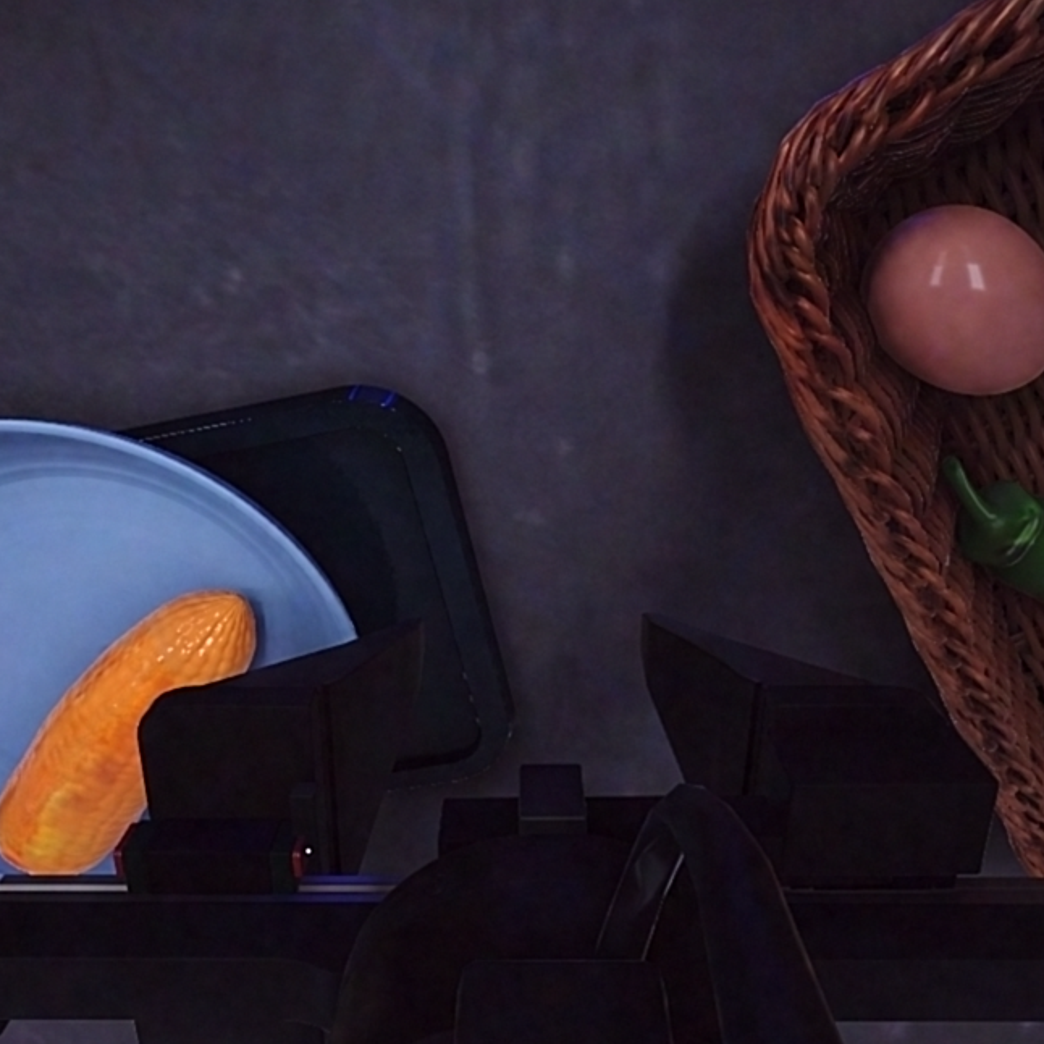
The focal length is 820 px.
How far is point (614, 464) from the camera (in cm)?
27.8
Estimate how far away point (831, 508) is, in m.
0.284
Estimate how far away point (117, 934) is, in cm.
11.6
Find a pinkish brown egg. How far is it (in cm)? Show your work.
Position in the image: (985, 309)
Edges: (892, 228), (1038, 374)
Size in pixels = sqrt((1038 - 892)**2 + (374 - 228)**2) = 206 px
Actual size ~ 5.3 cm
Depth = focal length * actual size / size in pixels = 820 * 5.3 / 206 = 21.1 cm
